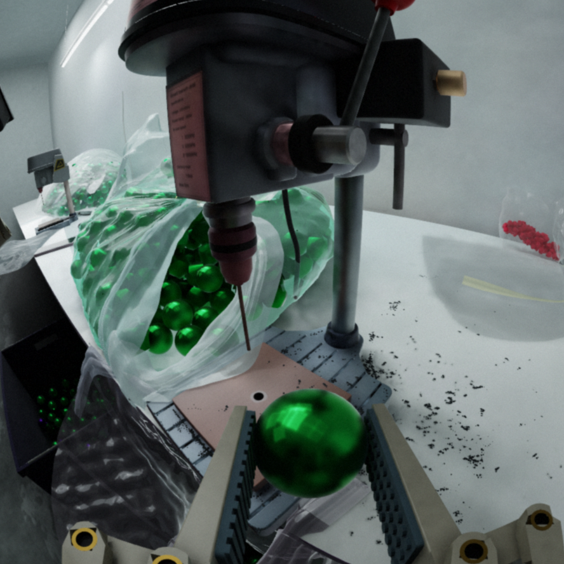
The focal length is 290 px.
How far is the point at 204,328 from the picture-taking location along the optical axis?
0.34m

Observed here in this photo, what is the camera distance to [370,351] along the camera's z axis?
0.32 metres

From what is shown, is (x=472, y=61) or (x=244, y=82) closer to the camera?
(x=244, y=82)

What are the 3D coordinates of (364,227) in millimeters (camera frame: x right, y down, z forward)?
(208, -139, 710)

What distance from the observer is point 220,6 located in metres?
0.07

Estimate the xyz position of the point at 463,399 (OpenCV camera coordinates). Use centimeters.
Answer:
(18.1, 12.0, 23.6)

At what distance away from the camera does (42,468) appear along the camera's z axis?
0.43m

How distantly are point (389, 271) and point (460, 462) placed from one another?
357 millimetres

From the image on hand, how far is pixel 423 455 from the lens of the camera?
19.4 centimetres

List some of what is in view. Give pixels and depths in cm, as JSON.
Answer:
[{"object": "green bauble", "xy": [291, 455], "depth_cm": 7.0}, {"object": "black bench drill press", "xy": [263, 77], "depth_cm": 11.3}]

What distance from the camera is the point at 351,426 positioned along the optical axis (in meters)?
0.08

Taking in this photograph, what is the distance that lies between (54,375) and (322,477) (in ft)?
4.45

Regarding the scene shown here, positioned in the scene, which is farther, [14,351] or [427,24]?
[14,351]

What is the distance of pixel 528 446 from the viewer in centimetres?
16.9

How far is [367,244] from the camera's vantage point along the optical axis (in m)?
0.61

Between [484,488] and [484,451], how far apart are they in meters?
0.04

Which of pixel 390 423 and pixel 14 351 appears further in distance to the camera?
pixel 14 351

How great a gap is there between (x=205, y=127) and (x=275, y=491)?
0.22 m
